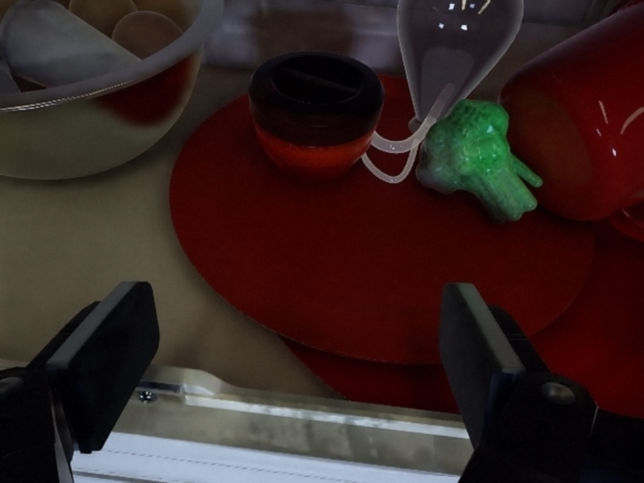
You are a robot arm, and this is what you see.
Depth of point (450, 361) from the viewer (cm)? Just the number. 10.9
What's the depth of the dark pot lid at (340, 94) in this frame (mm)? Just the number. 219
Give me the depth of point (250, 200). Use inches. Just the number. 9.1
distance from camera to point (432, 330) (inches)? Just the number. 7.0
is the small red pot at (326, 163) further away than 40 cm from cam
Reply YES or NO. NO
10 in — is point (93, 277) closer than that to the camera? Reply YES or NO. YES
